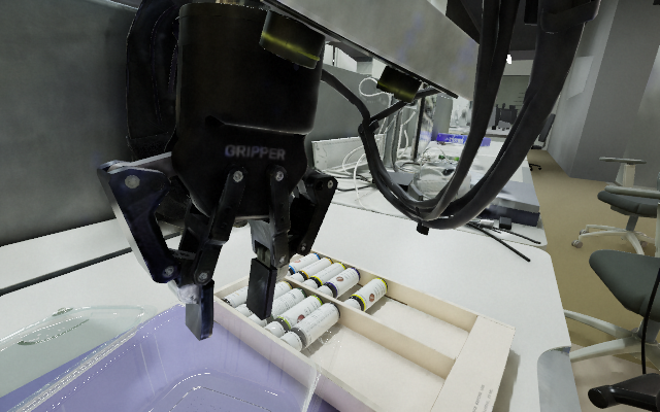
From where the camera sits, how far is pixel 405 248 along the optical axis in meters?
0.572

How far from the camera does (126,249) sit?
516mm

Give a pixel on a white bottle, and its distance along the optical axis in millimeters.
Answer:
(369, 299), 375 millimeters

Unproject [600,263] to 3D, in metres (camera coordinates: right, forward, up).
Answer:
(1.073, 1.250, -0.227)

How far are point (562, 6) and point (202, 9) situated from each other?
0.438 ft

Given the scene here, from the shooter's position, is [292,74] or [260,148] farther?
[260,148]

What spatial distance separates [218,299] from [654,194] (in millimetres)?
1760

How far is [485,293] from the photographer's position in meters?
0.441

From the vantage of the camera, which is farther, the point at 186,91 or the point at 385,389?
the point at 385,389

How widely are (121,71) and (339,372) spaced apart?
66.4 centimetres

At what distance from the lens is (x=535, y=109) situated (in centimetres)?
7.9

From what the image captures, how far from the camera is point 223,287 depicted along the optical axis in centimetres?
36.7

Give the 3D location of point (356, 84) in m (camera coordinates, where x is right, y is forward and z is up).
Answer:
(0.121, 1.448, 0.556)

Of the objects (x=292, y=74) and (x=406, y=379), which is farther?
(x=406, y=379)

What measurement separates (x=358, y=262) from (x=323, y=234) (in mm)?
126

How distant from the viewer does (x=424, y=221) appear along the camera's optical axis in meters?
0.165

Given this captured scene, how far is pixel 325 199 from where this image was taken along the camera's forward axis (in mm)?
221

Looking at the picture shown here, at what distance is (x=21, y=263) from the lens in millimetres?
451
